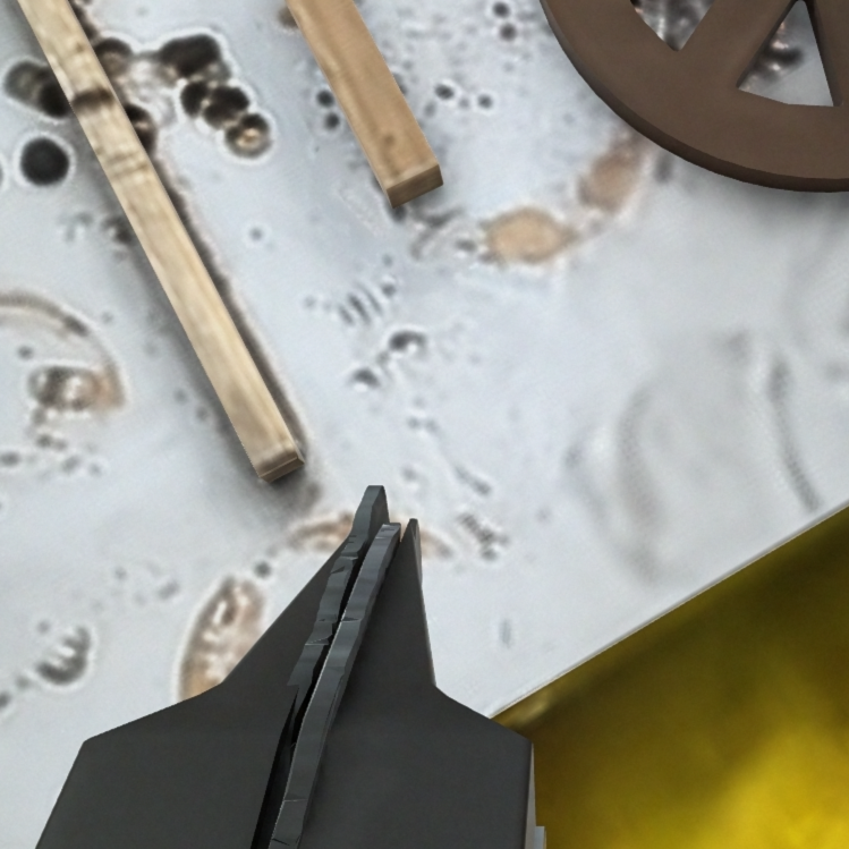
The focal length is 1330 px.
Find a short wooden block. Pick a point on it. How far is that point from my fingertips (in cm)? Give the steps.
Where the fingertips would meet: at (396, 502), depth ≈ 11.3 cm
Short wooden block: at (341, 24), depth ≈ 28.2 cm
Ahead = object depth - fingertip depth = 28.2 - 11.3 = 16.9 cm
Right of the fingertips ≈ -3.5 cm
Down from the fingertips ≈ -9.3 cm
Straight-line distance = sqrt(ahead^2 + right^2 + down^2) = sqrt(16.9^2 + (-3.5)^2 + (-9.3)^2) = 19.6 cm
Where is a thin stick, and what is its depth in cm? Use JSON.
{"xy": [153, 204], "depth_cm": 27.8}
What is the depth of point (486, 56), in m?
0.293
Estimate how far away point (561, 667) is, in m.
0.267
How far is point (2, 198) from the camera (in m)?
0.286
